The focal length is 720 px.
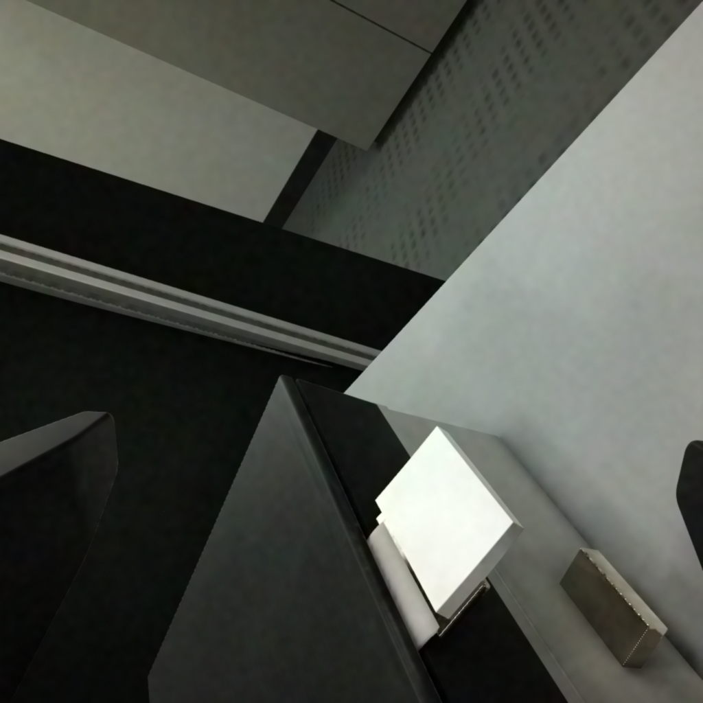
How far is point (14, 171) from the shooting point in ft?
2.007

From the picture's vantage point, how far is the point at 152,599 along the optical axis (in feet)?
1.555

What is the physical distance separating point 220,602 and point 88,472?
0.216 metres

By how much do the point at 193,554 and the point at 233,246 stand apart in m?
0.306

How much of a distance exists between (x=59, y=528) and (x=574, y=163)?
1.070ft

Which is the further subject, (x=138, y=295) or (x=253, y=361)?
(x=253, y=361)

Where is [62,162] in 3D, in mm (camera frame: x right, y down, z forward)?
(-260, -170, 642)

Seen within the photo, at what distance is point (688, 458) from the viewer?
0.107 meters

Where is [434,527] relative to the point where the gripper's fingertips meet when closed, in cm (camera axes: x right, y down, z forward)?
(1.5, 3.1, 8.3)

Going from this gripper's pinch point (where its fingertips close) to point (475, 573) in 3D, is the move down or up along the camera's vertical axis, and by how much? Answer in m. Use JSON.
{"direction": "down", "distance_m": 0.038}

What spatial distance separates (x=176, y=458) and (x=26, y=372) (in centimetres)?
12.4

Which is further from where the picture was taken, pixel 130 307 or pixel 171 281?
pixel 171 281

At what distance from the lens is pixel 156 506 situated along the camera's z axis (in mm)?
510

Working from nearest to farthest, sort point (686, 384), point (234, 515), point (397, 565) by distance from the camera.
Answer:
1. point (397, 565)
2. point (686, 384)
3. point (234, 515)

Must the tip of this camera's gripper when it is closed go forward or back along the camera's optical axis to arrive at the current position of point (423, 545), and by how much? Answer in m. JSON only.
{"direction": "forward", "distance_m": 0.082}

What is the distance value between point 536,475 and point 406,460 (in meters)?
0.076

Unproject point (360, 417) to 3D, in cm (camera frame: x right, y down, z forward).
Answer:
(0.4, 2.8, 29.9)

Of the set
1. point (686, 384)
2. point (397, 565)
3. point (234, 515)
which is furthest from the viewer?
point (234, 515)

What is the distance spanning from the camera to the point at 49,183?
24.51 inches

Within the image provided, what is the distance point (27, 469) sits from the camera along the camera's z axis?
0.083 metres

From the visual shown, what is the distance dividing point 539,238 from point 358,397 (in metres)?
0.184

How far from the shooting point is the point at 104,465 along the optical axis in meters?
0.105

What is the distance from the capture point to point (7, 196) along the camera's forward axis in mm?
594

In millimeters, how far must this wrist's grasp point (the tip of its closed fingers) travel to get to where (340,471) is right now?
141

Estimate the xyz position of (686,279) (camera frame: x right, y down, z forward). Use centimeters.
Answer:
(13.1, -2.8, 27.8)

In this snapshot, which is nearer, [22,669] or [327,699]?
[22,669]

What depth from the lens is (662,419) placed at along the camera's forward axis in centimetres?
27.1
